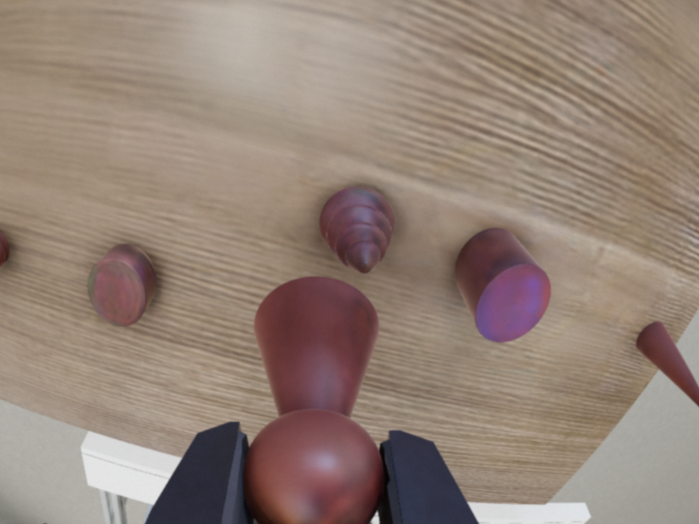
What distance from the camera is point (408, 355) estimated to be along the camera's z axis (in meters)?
0.251

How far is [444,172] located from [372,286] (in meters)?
0.068

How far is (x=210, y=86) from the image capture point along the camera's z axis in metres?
0.181

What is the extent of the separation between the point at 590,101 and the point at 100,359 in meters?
0.309

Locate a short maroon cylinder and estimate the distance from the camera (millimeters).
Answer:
[114,279], 201 millimeters

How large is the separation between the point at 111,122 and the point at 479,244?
0.183 meters

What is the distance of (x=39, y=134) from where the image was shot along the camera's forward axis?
0.182m

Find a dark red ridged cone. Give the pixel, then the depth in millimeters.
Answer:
(348, 226), 180 millimeters

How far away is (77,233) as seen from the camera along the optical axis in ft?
0.682

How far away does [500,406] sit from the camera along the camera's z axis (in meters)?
0.275

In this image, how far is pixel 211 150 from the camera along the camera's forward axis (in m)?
0.194

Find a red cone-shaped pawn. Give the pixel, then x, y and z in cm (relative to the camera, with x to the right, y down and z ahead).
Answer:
(297, 494), at (-1.0, 4.4, 7.6)

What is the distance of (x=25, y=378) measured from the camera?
253mm

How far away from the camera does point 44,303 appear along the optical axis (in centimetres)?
22.6

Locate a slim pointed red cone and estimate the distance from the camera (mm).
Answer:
[658, 336], 241 mm

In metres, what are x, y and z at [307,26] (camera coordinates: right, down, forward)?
(-0.017, -0.099, 0.172)

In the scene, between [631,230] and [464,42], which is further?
[631,230]

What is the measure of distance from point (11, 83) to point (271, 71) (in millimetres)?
135

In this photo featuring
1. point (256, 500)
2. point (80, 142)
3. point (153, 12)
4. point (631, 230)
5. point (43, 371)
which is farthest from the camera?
point (43, 371)

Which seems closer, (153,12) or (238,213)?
(153,12)

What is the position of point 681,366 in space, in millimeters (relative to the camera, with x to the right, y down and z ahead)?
(203, 61, 218)
